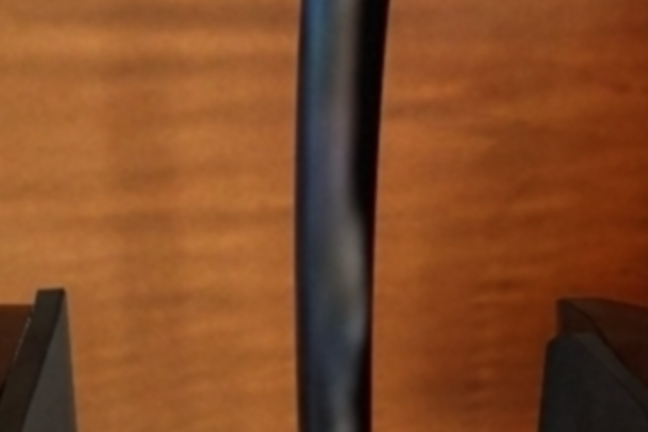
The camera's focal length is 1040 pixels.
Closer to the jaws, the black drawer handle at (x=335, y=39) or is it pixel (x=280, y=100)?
the black drawer handle at (x=335, y=39)
